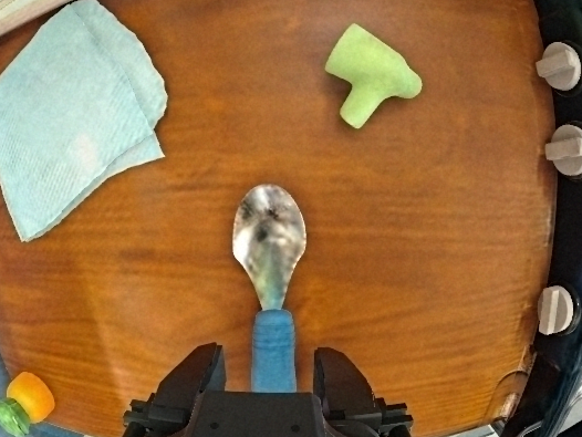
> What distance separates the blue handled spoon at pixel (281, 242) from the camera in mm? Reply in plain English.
From the lens, the blue handled spoon at pixel (281, 242) is about 135 millimeters away.
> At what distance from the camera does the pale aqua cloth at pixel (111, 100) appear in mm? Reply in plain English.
The image puts the pale aqua cloth at pixel (111, 100) at a depth of 120 millimeters.
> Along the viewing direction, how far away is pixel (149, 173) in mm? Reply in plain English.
The camera depth at pixel (149, 173) is 130 millimeters.
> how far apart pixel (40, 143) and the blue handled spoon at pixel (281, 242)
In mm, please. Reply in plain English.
Between pixel (40, 143) and the blue handled spoon at pixel (281, 242), the distance is 139 millimeters.
